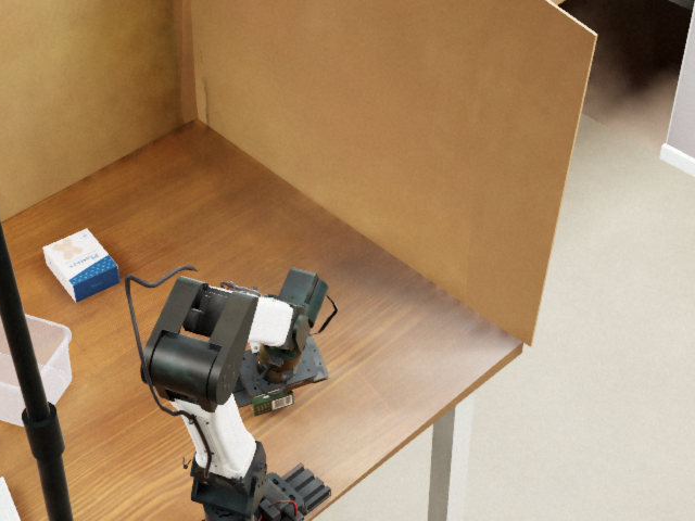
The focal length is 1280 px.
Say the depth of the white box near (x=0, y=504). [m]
1.7 m
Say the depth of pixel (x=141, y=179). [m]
2.2 m
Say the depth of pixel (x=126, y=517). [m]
1.7 m
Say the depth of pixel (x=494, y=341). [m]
2.0 m
